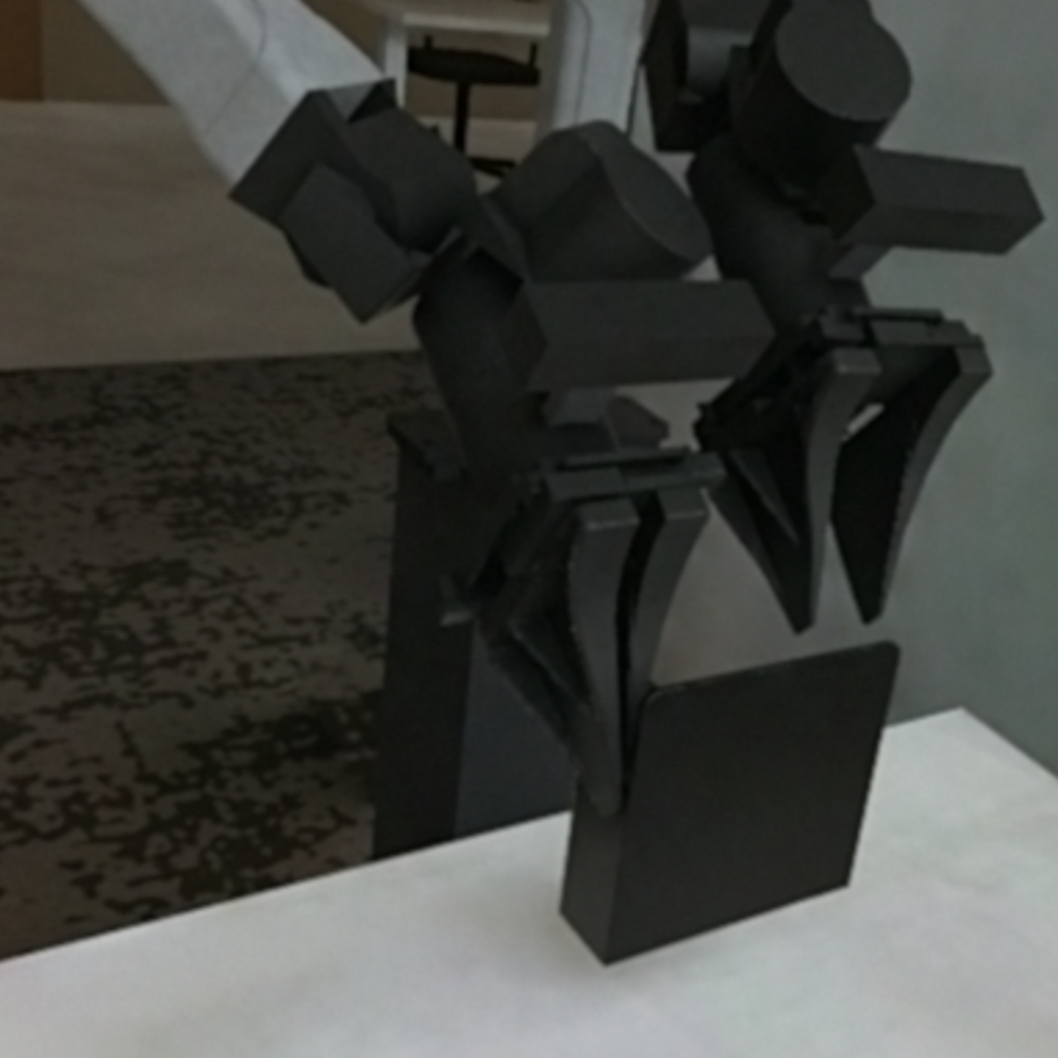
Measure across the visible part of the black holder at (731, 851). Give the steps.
Real size ≈ 13.4 cm
Opposite edges: (566, 848), (879, 745)
Apparent size = √((879 − 566)² + (848 − 745)²) = 330 px
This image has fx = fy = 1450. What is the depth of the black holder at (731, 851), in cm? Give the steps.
Distance from the camera = focal length × real size / apparent size = 1450 × 13.4 / 330 = 58.9 cm
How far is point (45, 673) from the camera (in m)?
2.135
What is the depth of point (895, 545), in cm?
60.8
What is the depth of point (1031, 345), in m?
1.383
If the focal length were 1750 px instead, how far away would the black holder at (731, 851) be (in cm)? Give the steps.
Distance from the camera = focal length × real size / apparent size = 1750 × 13.4 / 330 = 71.1 cm
